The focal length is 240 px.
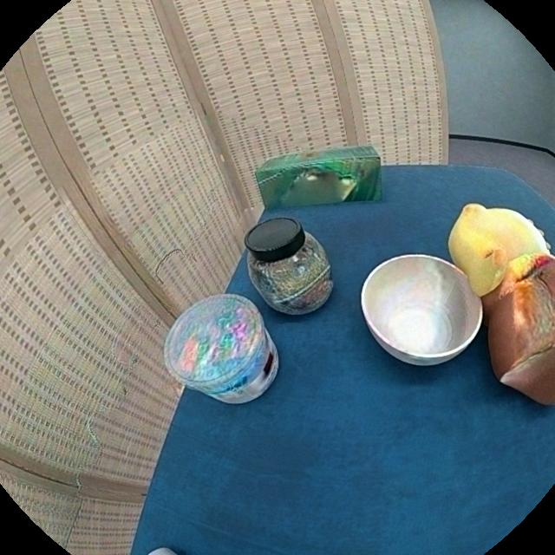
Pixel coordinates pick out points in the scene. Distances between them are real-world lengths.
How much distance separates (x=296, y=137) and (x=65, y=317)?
2.529ft

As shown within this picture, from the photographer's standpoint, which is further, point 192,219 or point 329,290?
point 192,219

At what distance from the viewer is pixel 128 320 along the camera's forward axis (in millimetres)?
403

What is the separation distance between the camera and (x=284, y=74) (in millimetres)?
533

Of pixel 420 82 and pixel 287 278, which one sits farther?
pixel 420 82

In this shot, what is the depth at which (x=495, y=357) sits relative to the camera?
0.125 metres

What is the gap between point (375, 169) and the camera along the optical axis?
0.378 m

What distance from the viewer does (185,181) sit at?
21.31 inches

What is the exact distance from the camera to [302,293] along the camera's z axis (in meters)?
0.247

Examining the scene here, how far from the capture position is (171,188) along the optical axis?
500 millimetres

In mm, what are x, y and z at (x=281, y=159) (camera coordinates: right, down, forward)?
(8, -252, 468)

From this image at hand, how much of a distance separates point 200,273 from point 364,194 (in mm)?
448

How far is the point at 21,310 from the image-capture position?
0.658 ft

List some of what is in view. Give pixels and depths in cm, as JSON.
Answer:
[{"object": "green box", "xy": [313, 189], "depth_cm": 44.6}, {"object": "clear jar", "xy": [299, 273], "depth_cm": 23.6}, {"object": "white bowl", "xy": [434, 293], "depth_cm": 22.6}]

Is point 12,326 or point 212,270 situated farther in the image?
point 212,270

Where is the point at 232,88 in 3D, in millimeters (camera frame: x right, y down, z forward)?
(-131, -553, 536)

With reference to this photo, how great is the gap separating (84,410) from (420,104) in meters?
1.293

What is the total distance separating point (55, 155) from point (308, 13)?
775 mm
